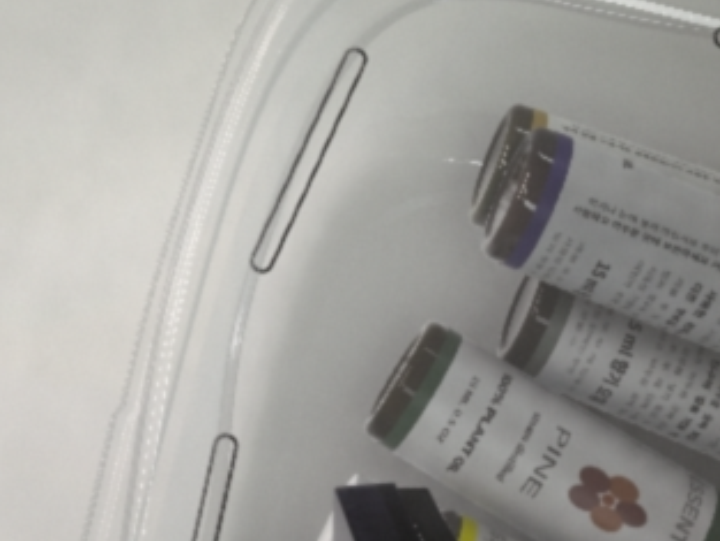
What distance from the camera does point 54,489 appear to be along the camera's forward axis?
249 millimetres

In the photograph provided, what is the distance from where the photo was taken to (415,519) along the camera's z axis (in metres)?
0.16

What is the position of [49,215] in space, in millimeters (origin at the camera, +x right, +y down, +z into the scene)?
(-59, -10, 259)

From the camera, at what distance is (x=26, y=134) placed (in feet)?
0.86

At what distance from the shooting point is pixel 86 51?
0.27m

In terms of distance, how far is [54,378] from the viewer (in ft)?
0.83

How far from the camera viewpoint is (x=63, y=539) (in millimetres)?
248

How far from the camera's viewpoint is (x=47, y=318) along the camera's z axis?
10.04 inches

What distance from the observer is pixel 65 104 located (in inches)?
10.39

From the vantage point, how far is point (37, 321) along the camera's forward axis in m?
0.26
